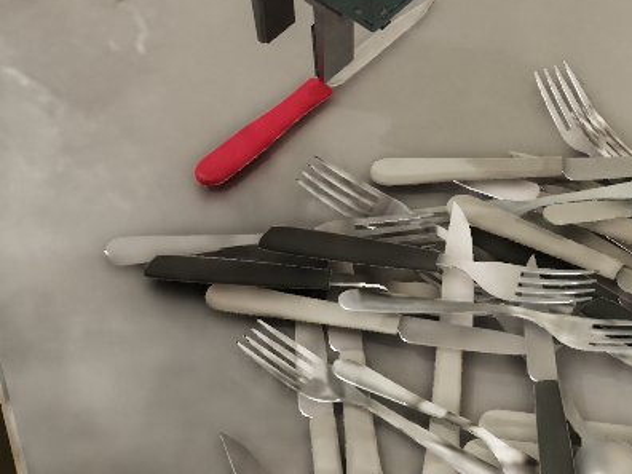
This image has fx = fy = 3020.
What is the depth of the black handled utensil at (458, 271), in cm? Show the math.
Actual span ≈ 18.2 cm
Endpoints: (258, 243), (595, 291)
Apparent span = √((595 − 258)² + (291 − 243)²) = 340 px
Distance = focal length × actual span / apparent span = 3020 × 18.2 / 340 = 161.7 cm
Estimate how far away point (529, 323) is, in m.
1.585
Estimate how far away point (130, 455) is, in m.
1.534
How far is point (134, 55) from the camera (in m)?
1.725
